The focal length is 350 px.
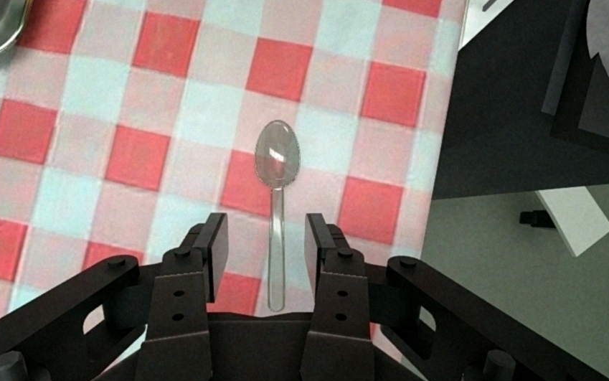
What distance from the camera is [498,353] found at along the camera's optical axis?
75 millimetres

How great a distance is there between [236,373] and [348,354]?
0.073 feet

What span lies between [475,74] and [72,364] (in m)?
0.416

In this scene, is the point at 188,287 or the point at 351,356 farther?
the point at 188,287

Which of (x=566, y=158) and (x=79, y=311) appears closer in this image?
(x=79, y=311)

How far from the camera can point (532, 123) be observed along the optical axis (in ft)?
0.912

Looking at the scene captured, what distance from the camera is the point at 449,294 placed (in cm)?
9.5

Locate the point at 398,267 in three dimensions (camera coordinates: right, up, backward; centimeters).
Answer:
(2.8, -2.3, -10.8)

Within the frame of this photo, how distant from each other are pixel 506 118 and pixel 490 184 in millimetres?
214

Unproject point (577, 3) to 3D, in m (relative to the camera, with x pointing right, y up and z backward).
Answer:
(0.191, 0.131, -0.263)

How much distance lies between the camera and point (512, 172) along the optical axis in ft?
1.344

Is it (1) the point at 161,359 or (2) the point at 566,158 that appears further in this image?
(2) the point at 566,158

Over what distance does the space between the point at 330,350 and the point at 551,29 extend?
0.315 metres

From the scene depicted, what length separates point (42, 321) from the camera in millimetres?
76

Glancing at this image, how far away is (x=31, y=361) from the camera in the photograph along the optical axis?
0.236ft

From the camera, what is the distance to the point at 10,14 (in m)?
0.218

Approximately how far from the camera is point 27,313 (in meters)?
0.078
